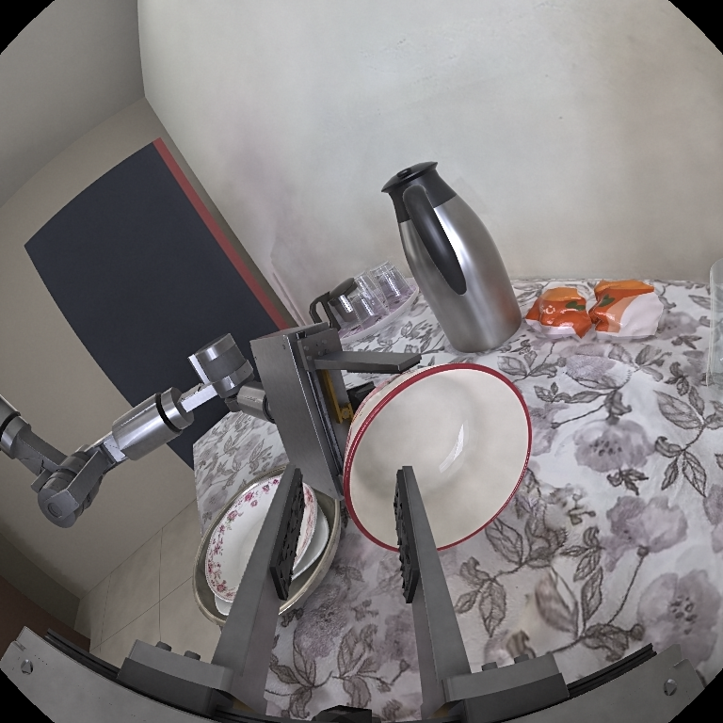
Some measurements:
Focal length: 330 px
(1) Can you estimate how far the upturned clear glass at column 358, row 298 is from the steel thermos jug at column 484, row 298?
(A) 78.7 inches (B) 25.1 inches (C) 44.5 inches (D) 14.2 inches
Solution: (D) 14.2 inches
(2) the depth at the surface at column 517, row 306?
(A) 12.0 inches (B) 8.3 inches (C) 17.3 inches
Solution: (C) 17.3 inches
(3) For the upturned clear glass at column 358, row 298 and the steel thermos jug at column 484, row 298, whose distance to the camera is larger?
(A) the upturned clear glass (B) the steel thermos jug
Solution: (A) the upturned clear glass
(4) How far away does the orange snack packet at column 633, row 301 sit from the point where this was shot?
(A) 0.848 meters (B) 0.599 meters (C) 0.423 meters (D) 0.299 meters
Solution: (D) 0.299 meters
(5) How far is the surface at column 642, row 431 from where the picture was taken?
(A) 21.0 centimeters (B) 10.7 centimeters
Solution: (A) 21.0 centimeters
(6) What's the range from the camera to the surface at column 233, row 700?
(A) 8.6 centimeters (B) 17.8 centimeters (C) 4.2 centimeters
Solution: (C) 4.2 centimeters
